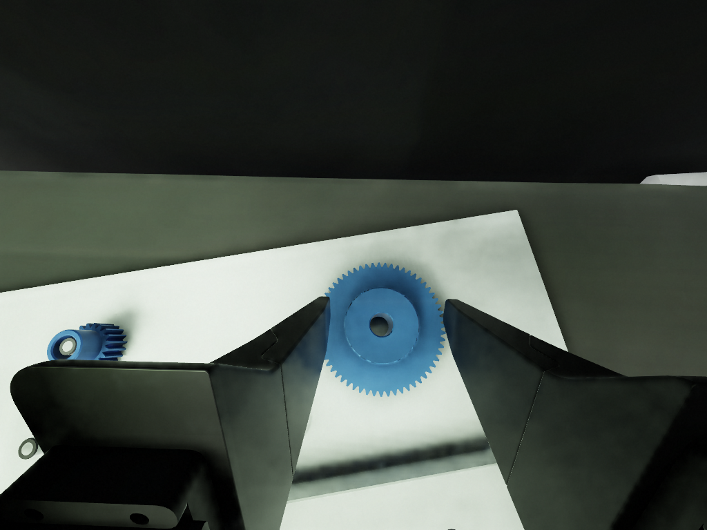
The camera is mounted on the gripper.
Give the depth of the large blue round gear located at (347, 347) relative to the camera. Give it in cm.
12.7cm
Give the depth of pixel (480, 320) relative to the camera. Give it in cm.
8.4cm
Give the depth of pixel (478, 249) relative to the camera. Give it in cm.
14.8cm
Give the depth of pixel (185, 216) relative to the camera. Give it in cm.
16.4cm
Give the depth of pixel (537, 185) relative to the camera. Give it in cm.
16.5cm
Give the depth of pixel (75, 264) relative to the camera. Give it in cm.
15.8cm
